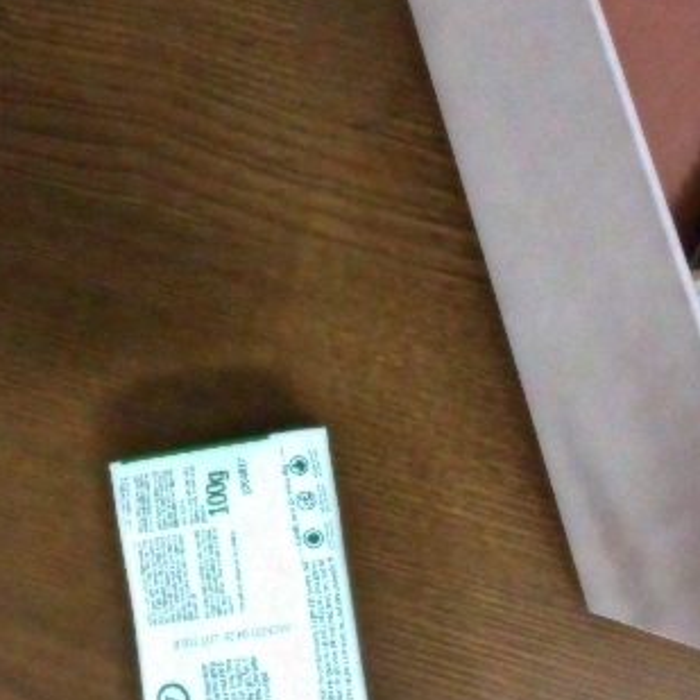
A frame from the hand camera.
closer to camera: the surface at (30, 440) or the surface at (644, 127)? the surface at (30, 440)
Distance from the surface at (257, 272) to the surface at (370, 48)? Answer in mm. 77 millimeters
Given the surface at (461, 569) and the surface at (370, 48), return the one farther from the camera. the surface at (370, 48)
Depth of the surface at (370, 601) from the viewer? Answer in mm. 201 millimeters
What's the spatial distance between the surface at (644, 127) and the surface at (370, 601)? Answer in mm. 156 millimeters
Tell me how far into the scene the surface at (257, 272) sits, measured from the camera. Answer in mm. 220 millimeters
What is the distance between the camera and the surface at (513, 268)? Answer in mm. 203 millimeters
